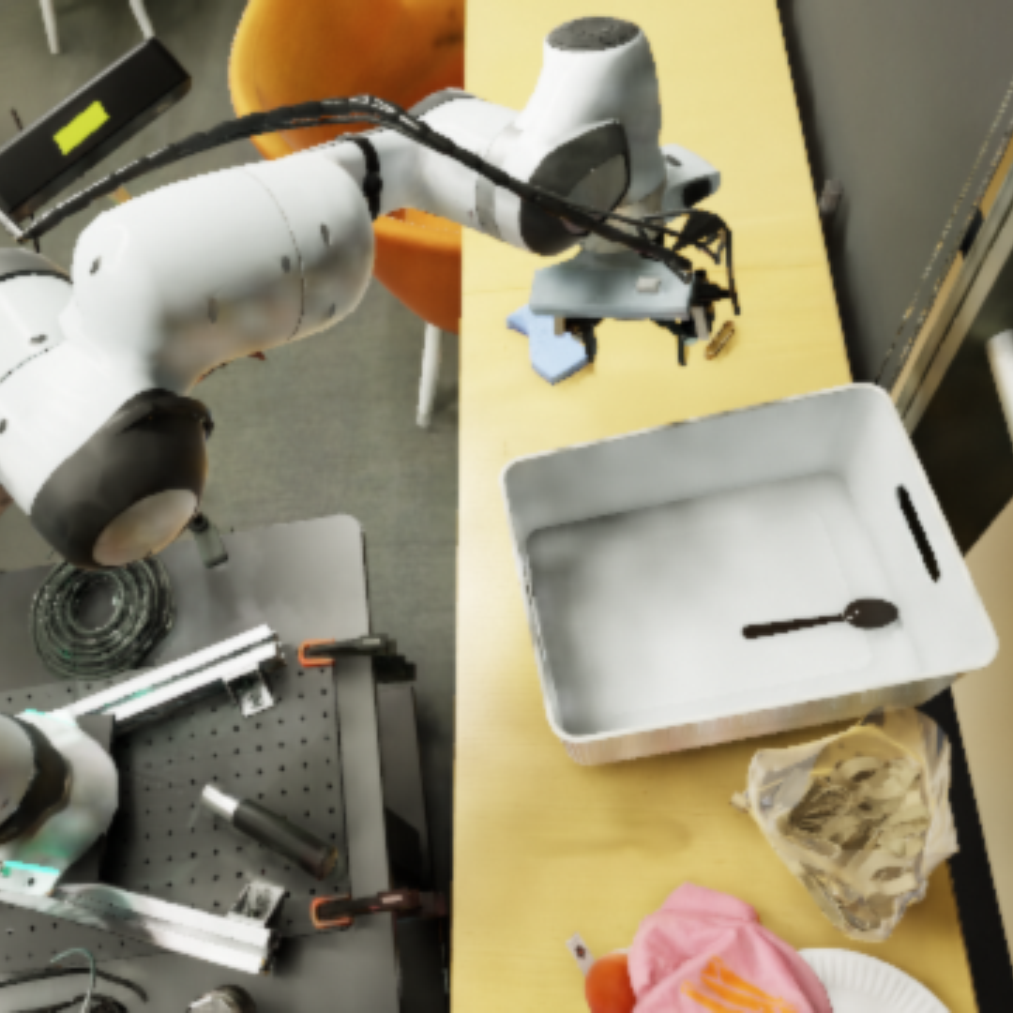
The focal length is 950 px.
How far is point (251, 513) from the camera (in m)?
2.030
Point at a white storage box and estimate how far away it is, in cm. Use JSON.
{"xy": [620, 654], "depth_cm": 99.8}
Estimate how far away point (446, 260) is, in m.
1.479
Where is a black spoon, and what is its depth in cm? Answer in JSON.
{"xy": [870, 609], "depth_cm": 95.7}
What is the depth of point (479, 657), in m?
1.037
